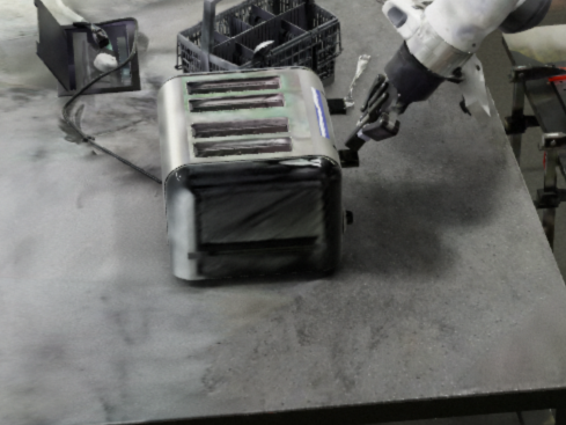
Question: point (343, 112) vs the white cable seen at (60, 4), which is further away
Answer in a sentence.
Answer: It would be the white cable seen at (60, 4).

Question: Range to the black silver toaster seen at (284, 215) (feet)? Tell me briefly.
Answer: 8.2ft from the camera.

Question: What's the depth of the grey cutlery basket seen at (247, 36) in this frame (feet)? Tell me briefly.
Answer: 9.4ft or so.

